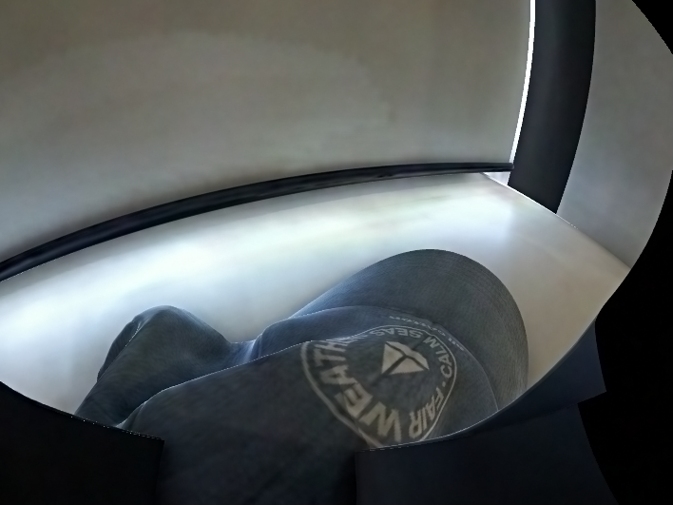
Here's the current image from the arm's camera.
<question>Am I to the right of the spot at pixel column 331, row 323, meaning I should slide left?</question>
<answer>no</answer>
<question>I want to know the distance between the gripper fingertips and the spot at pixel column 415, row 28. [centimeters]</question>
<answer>36.0 centimeters</answer>
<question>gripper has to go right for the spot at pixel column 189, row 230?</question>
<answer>no</answer>
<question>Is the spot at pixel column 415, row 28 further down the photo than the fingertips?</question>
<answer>no</answer>
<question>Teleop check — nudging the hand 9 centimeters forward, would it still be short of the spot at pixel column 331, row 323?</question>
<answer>no</answer>
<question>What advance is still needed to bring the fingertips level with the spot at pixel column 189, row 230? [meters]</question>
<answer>0.217 meters</answer>
